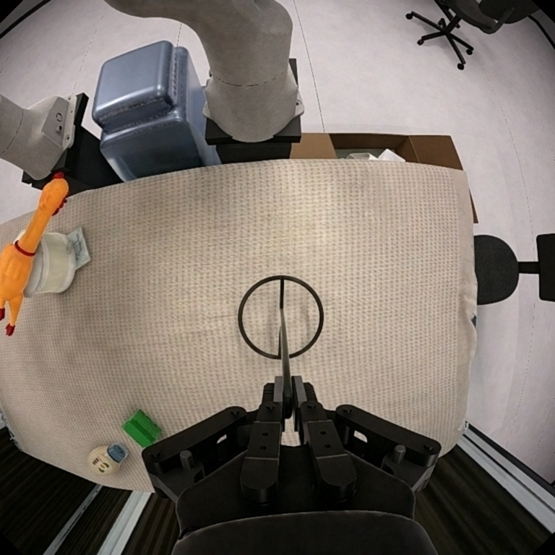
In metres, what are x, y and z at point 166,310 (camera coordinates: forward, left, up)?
(0.434, 0.199, -0.059)

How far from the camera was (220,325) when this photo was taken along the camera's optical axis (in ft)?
1.44

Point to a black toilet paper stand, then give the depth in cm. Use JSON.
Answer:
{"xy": [285, 360], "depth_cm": 18.3}

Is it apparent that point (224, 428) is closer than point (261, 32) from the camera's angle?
Yes

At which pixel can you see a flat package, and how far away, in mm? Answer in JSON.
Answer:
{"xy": [84, 256], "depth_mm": 416}

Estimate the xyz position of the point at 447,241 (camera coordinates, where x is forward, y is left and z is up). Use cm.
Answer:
(45.1, -35.0, 7.5)

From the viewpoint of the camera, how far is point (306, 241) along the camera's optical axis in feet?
1.44

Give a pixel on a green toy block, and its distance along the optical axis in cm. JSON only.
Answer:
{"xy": [151, 431], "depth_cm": 41.3}

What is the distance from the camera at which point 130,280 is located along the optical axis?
1.409ft

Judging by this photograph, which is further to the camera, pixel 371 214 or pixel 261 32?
pixel 371 214

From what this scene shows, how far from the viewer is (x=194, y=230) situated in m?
0.43

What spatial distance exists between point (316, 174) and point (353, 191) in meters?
0.07

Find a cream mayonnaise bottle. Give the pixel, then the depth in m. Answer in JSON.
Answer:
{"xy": [101, 457], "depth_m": 0.398}

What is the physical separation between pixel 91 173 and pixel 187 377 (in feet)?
1.81

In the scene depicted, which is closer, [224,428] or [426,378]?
[224,428]

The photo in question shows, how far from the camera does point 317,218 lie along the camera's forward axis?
17.28 inches

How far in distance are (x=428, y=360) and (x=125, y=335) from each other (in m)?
0.61

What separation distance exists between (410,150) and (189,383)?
3.573 ft

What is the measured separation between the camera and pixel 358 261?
44.5cm

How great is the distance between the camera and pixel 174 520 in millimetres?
546

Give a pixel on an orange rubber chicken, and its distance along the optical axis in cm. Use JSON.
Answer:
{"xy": [20, 271], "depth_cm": 27.7}

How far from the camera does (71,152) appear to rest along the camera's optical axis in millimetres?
400
